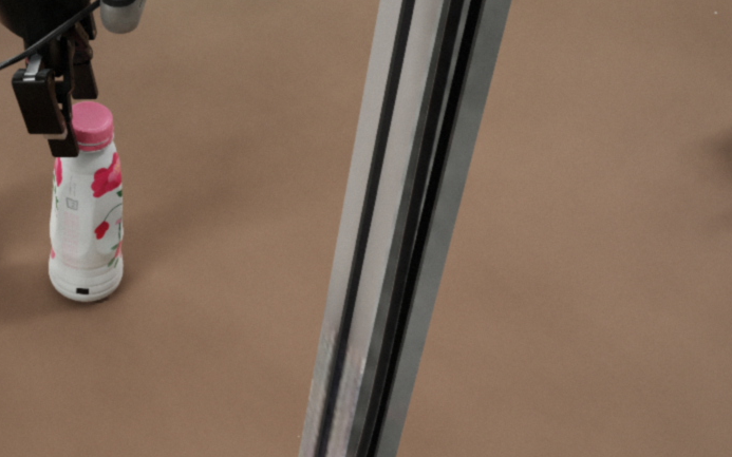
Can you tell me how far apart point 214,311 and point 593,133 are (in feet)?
1.60

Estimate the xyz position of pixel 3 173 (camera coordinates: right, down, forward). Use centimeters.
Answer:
(-35.1, -5.3, 151.2)

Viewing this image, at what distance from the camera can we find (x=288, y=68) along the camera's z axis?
167.9cm

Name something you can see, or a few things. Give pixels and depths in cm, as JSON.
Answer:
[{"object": "drink bottle", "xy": [75, 274], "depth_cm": 138.5}]

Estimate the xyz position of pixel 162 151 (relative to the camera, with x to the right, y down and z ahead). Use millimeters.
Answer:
(-204, -77, 1564)

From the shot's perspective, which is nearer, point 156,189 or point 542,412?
point 542,412

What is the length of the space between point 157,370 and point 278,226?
21.4cm

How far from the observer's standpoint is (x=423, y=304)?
0.77 metres

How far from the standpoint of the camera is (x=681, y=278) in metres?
1.54

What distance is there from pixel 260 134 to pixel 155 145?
109 mm

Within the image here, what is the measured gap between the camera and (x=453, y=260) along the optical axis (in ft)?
4.98

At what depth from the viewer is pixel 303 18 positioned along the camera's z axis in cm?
174.1

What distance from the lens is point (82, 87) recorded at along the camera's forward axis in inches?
51.59

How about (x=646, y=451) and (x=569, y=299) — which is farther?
(x=569, y=299)

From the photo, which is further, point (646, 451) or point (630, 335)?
point (630, 335)

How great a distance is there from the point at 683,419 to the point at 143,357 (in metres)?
0.49

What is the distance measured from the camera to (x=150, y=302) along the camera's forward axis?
1.43 metres

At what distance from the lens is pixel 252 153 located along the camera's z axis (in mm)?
1580
